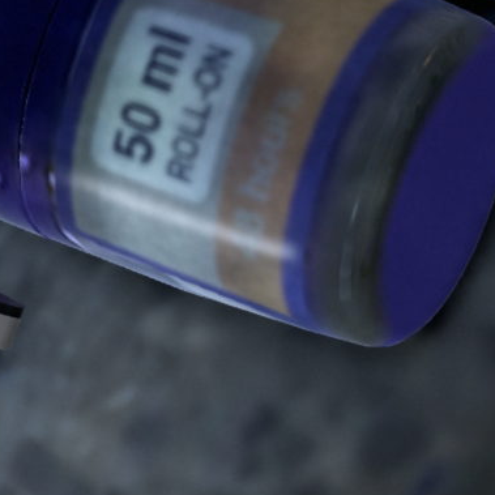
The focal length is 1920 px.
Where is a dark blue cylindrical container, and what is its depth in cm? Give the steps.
Location: (213, 101)
Endpoints: (40, 49), (493, 200)
Size in the image = √((493 - 40)² + (200 - 49)²) = 478 px
Physical size ≈ 7.2 cm
Depth = focal length × physical size / size in the image = 1920 × 7.2 / 478 = 28.9 cm
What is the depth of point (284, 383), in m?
0.297
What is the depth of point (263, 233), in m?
0.271
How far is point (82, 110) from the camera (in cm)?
29.0
